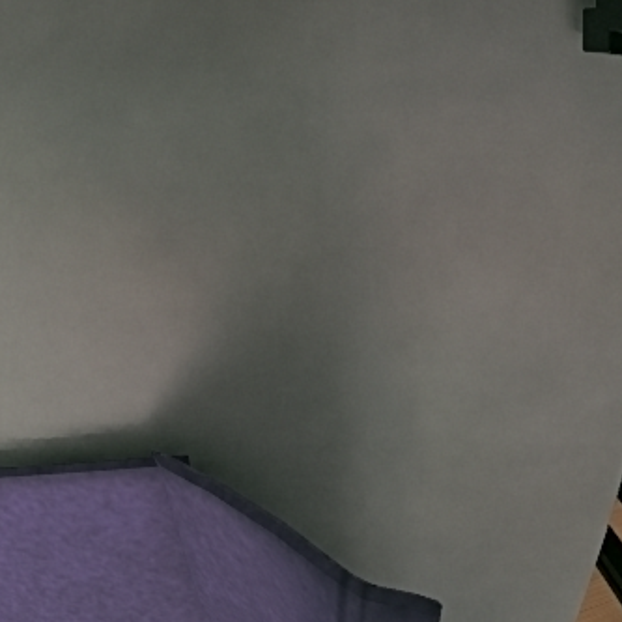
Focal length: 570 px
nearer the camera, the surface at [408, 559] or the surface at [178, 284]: the surface at [178, 284]
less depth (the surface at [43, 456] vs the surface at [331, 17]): the surface at [331, 17]
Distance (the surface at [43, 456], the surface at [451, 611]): 15.4 cm
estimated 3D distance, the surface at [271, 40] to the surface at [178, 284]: 5.5 cm
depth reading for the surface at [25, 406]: 12.8 cm
